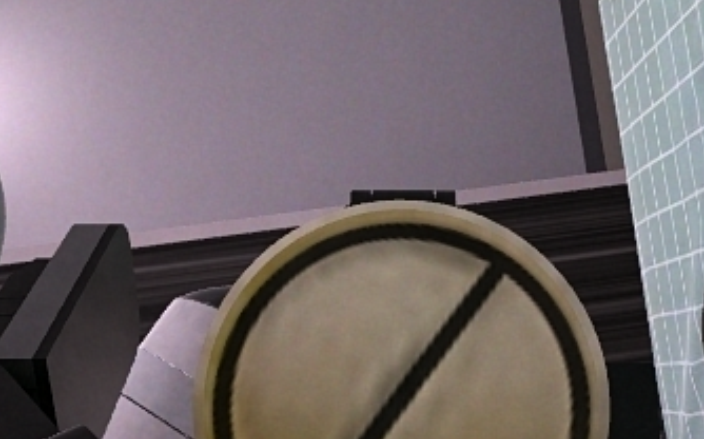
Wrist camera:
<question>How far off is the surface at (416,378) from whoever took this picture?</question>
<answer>roughly 5.2 in</answer>
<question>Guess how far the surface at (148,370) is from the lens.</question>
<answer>roughly 16.2 in</answer>
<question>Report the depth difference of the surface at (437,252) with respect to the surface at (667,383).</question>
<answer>roughly -34.7 in</answer>
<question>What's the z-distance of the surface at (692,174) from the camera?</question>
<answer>roughly 34.1 in</answer>
